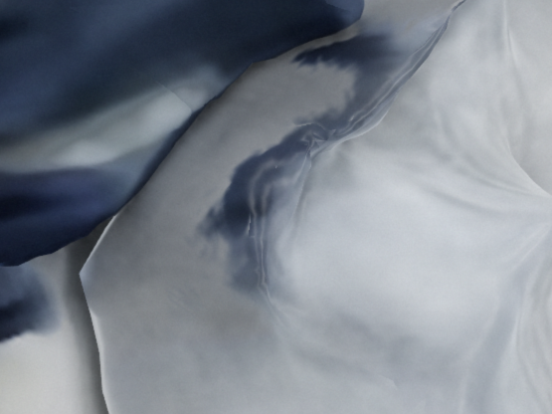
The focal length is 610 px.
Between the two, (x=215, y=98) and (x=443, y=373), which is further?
(x=215, y=98)

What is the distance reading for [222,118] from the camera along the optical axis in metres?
0.203

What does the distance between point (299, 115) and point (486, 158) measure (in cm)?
6.7

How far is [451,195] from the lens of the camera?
183 millimetres

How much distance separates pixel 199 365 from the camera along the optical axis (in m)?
0.180

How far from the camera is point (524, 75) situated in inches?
8.65

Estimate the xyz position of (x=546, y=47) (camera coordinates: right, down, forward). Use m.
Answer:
(0.100, -0.059, 0.231)

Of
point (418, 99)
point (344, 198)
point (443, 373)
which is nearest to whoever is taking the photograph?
point (443, 373)

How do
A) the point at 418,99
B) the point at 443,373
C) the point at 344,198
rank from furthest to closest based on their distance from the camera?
the point at 418,99, the point at 344,198, the point at 443,373

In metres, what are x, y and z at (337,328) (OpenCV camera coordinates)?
(0.015, 0.031, 0.157)

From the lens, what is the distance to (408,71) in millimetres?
171

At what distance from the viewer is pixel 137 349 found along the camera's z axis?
191 millimetres

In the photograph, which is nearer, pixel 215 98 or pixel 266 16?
pixel 266 16

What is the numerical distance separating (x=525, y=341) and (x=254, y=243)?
0.289 feet

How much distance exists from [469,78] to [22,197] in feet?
0.489

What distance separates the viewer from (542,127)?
224mm

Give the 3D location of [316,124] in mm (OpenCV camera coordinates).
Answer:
(11, -23, 173)

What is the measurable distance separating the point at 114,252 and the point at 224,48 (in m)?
0.075

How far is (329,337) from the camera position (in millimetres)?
156

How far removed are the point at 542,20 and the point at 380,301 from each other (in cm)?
14.5

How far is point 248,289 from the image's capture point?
0.512 ft

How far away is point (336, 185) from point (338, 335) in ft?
0.151

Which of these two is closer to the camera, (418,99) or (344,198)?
(344,198)
